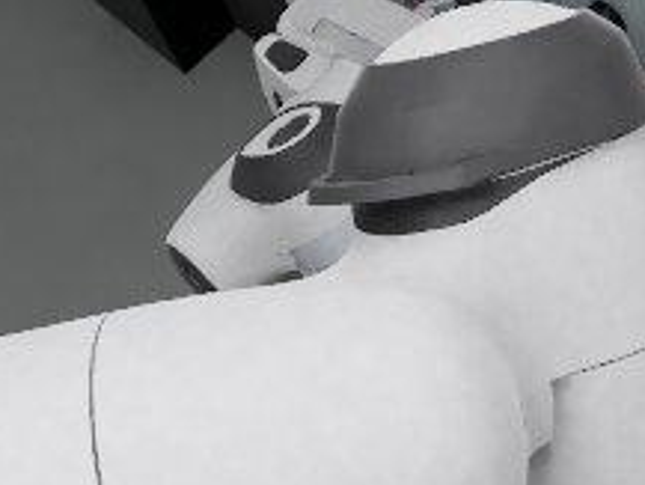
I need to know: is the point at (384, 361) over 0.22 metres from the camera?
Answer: Yes.
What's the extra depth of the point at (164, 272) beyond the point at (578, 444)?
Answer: About 1.831 metres.
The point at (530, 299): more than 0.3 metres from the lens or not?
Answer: Yes.
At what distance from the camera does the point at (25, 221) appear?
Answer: About 2.396 metres.
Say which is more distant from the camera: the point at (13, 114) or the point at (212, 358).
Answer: The point at (13, 114).
